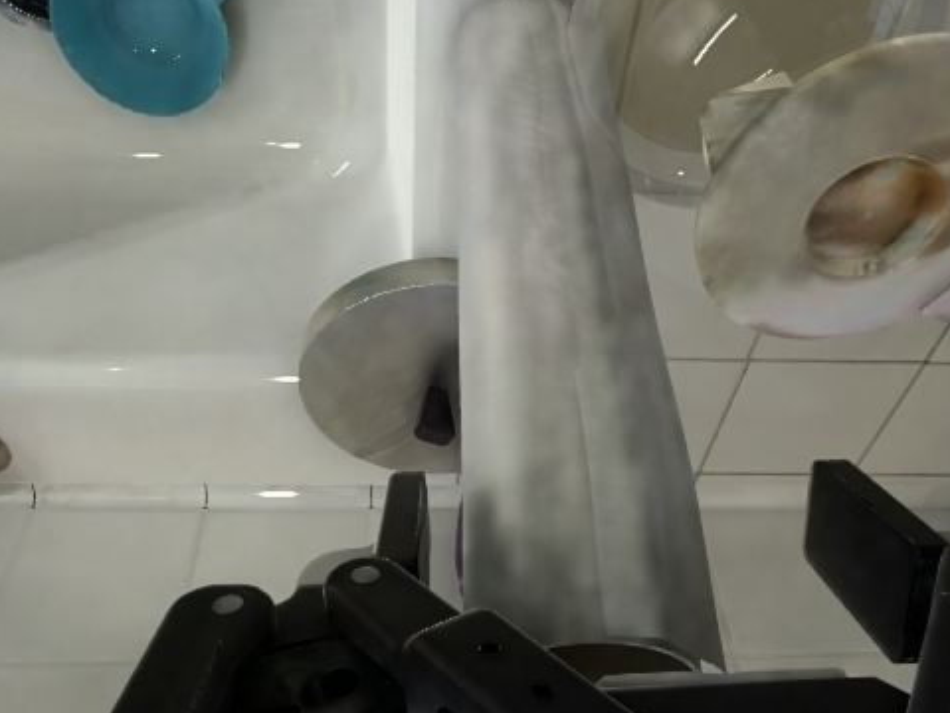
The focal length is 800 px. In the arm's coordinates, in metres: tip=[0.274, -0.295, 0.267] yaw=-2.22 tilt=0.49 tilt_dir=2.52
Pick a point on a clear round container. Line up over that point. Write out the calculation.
Clear round container: at (897, 18)
Going straight down, the gripper lands at: (513, 28)
Gap right in the picture: about 0.090 m
Gap up in the picture: about 0.050 m
Picture right, in the arm's axes = (cos(yaw), sin(yaw)) = (cos(-2.22), sin(-2.22)) = (-0.605, -0.797)
Picture up, in the arm's axes = (-sin(yaw), cos(yaw)) = (0.797, -0.605)
Move = gap right * picture right + gap up * picture up = 0.090 * (-0.605, -0.797) + 0.050 * (0.797, -0.605) = (-0.015, -0.102) m
New position = tip + move = (0.274, -0.295) + (-0.015, -0.102) = (0.259, -0.397) m
Length of the move = sqrt((-0.015)^2 + (-0.102)^2) = 0.103 m
Lined up before moving (within 0.02 m)? 0.103 >= 0.02, so no
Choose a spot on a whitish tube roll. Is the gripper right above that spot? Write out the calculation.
Whitish tube roll: at (531, 363)
Going straight down, the gripper lands at: (513, 28)
Gap right in the picture: about -0.014 m (as if seen from straight overhead; perspective puts the point's pixel right of the landing spot)
Gap up in the picture: about 0.015 m (as if seen from straight overhead; perspective puts the point's pixel below the landing spot)
Picture right, in the arm's axes = (cos(yaw), sin(yaw)) = (cos(-2.22), sin(-2.22)) = (-0.605, -0.797)
Picture up, in the arm's axes = (-sin(yaw), cos(yaw)) = (0.797, -0.605)
Move = gap right * picture right + gap up * picture up = -0.014 * (-0.605, -0.797) + 0.015 * (0.797, -0.605) = (0.020, 0.002) m
New position = tip + move = (0.274, -0.295) + (0.020, 0.002) = (0.294, -0.293) m
Length of the move = sqrt(0.020^2 + 0.002^2) = 0.02010 m
Lined up (within 0.02 m)? 0.02010 >= 0.02, so no
